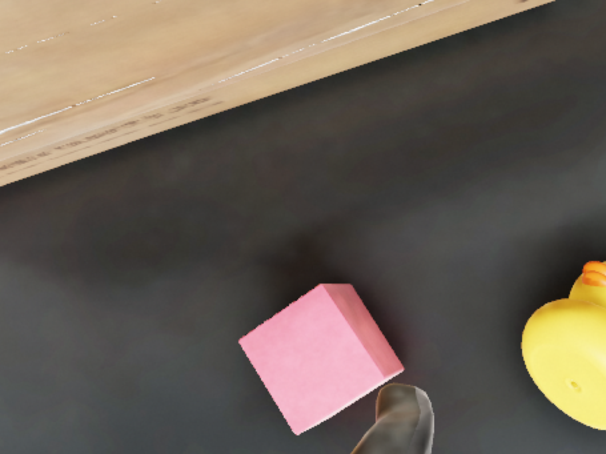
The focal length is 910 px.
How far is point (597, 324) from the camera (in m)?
0.268
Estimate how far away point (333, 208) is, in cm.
32.5
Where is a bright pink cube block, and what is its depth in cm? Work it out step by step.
Position in the image: (308, 360)
Edge pixels: (289, 305), (351, 404)
Size in pixels = sqrt((351 - 289)^2 + (404 - 305)^2) = 117 px
Real size: about 3.7 cm
Distance from the camera = focal length * real size / size in pixels = 910 * 3.7 / 117 = 28.8 cm
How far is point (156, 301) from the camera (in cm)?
34.1
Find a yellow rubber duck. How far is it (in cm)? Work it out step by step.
Position in the image: (585, 346)
Edge pixels: (590, 426), (592, 260)
Size in pixels = sqrt((592 - 590)^2 + (426 - 260)^2) = 166 px
Real size: about 5.3 cm
Distance from the camera = focal length * real size / size in pixels = 910 * 5.3 / 166 = 29.1 cm
